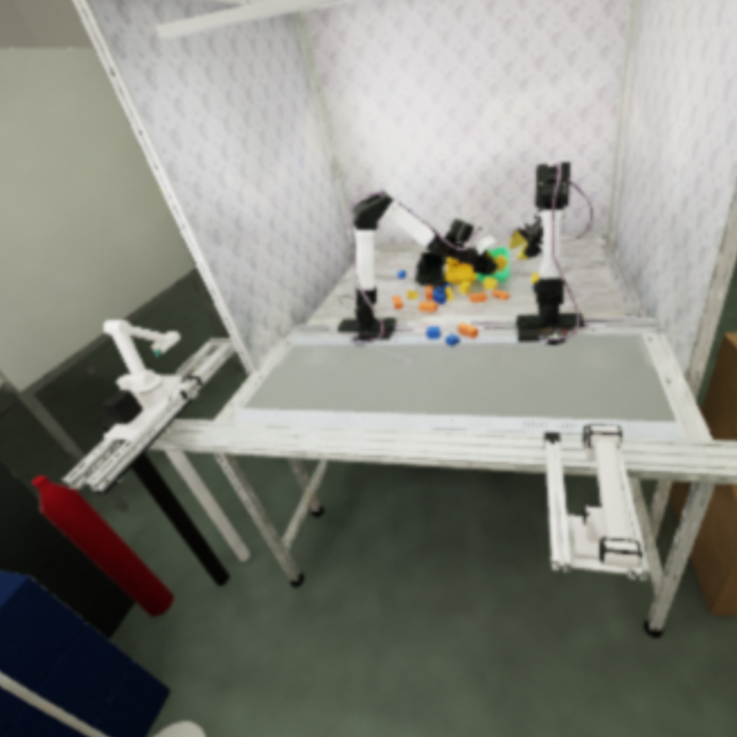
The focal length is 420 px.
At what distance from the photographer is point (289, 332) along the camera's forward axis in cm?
160.2

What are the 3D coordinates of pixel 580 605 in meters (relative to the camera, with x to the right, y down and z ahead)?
(0.708, 0.762, 1.344)

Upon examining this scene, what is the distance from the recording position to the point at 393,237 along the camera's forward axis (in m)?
2.076

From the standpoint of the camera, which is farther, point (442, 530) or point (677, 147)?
point (442, 530)

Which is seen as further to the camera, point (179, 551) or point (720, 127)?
point (179, 551)

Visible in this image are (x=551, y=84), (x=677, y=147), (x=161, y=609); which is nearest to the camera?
(x=677, y=147)

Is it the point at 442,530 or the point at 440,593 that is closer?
the point at 440,593

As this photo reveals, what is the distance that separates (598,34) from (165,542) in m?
2.623

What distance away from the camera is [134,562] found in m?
1.584

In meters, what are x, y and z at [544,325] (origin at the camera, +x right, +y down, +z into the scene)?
(0.557, -0.139, 1.233)

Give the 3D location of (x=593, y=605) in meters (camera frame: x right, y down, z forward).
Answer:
(0.749, 0.759, 1.332)

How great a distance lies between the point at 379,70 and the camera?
5.417ft

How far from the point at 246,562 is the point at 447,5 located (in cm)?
225.0

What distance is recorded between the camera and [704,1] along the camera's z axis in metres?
0.795

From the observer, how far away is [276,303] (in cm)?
152.9

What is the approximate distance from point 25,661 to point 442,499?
4.218 feet

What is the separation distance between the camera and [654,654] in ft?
3.904

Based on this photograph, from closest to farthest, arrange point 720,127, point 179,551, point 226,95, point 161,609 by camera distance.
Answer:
point 720,127 → point 226,95 → point 161,609 → point 179,551

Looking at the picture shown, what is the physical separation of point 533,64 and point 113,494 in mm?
2532

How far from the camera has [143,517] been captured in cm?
213.4

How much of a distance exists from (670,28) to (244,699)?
7.558ft

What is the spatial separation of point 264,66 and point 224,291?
0.820 metres

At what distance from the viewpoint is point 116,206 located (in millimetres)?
2078
